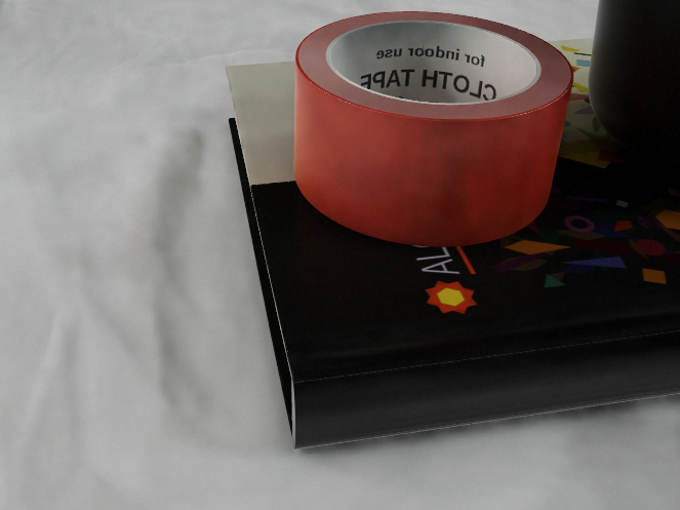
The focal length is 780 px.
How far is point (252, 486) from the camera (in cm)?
21.8
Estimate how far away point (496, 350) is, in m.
0.221
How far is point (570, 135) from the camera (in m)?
0.326
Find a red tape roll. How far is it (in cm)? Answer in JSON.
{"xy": [464, 133], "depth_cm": 24.1}
